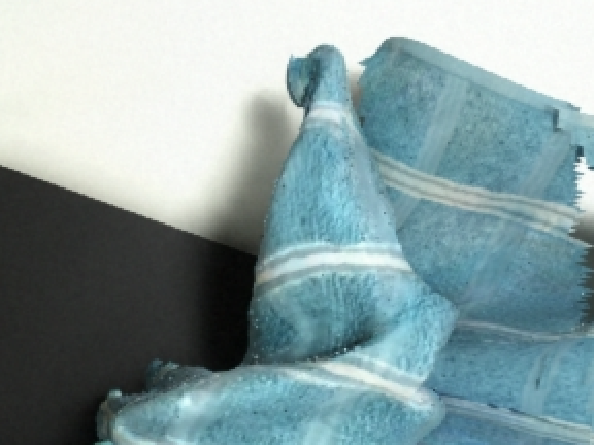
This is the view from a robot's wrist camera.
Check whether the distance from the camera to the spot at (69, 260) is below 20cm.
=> No
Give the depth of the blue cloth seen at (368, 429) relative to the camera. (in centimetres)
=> Roughly 30.3cm
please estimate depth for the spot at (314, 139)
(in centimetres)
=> Roughly 30.8cm
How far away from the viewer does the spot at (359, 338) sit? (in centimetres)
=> Roughly 29.0cm
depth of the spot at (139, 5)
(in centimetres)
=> Roughly 40.0cm
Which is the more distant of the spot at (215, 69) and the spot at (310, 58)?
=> The spot at (215, 69)
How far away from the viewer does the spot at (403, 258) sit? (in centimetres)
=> Roughly 32.0cm
